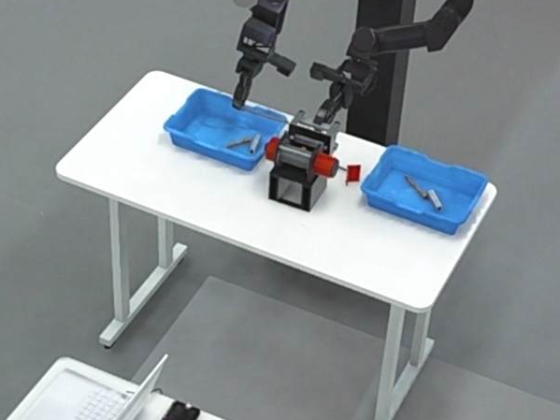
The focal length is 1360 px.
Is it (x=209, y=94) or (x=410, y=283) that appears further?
(x=209, y=94)

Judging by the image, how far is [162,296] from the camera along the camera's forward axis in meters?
4.703

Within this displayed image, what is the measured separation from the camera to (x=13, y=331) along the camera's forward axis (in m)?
4.549

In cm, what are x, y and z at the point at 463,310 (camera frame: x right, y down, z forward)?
(63.5, 34.6, 472.4)

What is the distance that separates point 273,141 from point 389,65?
2.507 feet

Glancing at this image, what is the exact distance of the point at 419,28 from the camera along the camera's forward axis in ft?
13.134

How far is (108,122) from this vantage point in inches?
165.81

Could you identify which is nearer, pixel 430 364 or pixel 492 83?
pixel 430 364

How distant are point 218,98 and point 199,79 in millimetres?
1465

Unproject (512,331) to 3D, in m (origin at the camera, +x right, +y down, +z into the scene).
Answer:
(0.795, 0.415, 4.657)

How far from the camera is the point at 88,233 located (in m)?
4.927

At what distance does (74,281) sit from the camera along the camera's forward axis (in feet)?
15.555

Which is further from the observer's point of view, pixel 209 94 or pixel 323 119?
pixel 209 94

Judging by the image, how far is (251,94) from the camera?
18.367 ft

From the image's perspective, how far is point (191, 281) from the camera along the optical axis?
476.8 cm

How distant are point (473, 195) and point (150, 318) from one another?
124.7 centimetres

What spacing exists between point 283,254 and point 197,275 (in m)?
1.040
